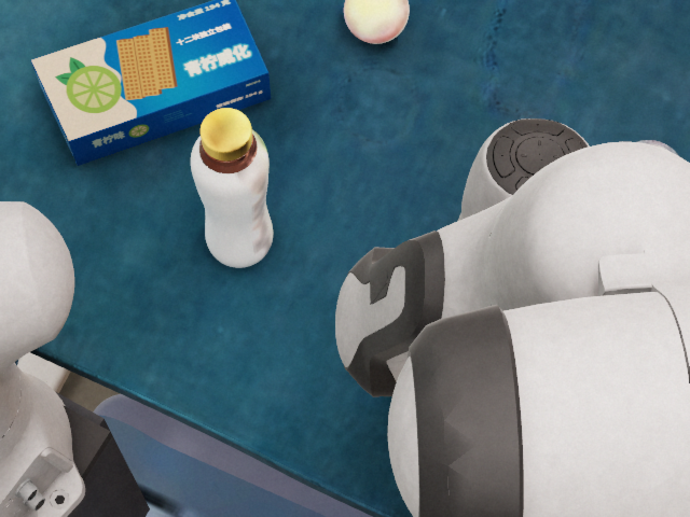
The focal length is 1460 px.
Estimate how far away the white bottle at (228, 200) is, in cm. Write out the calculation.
Actual span ≈ 5.3 cm
Endpoints: (204, 204), (266, 196)
Apparent span = √((266 − 204)² + (204 − 196)²) = 63 px
Depth = focal length × actual span / apparent span = 1460 × 5.3 / 63 = 122.8 cm
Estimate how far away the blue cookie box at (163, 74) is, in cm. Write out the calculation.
Actual span ≈ 19.8 cm
Endpoints: (53, 113), (255, 43)
Apparent span = √((255 − 53)² + (113 − 43)²) = 214 px
Depth = focal length × actual span / apparent span = 1460 × 19.8 / 214 = 135.1 cm
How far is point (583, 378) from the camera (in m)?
0.55
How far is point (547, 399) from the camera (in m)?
0.54
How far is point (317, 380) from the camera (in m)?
1.29
